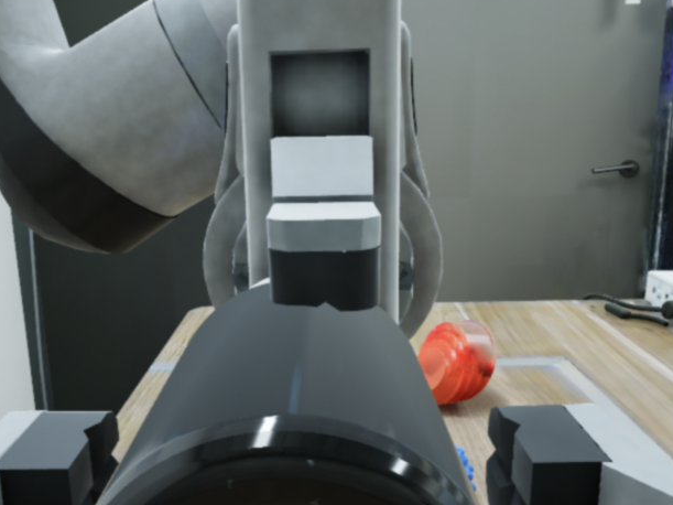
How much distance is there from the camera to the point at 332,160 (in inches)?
4.44

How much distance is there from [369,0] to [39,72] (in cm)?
19.8

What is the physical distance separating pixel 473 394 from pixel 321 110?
1.565 ft

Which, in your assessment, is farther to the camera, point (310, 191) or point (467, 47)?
point (467, 47)

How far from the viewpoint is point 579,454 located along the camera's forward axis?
74 millimetres

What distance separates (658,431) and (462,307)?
0.356m

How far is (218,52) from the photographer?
0.244 m

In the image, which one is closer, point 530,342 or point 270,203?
point 270,203

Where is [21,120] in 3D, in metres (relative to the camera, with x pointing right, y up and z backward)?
(-0.139, 0.058, -0.250)

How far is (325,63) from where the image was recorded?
0.134 metres

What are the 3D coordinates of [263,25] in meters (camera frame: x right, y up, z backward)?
(-0.016, 0.049, -0.125)

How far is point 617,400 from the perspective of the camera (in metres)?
0.580

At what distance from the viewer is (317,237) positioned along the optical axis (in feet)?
0.289

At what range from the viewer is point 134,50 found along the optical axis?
0.814ft

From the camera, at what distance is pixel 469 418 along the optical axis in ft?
1.801

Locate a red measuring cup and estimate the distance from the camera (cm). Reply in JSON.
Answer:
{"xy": [454, 355], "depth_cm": 55.4}

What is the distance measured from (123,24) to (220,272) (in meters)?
0.130
